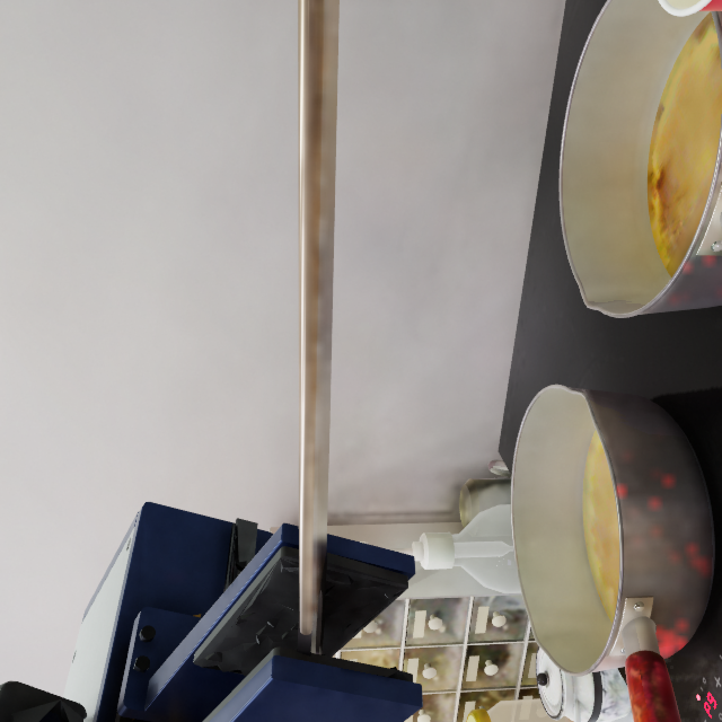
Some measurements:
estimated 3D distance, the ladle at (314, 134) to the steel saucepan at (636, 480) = 21.0 inches.
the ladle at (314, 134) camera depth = 2.6 inches.
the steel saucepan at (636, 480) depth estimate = 21.7 inches.
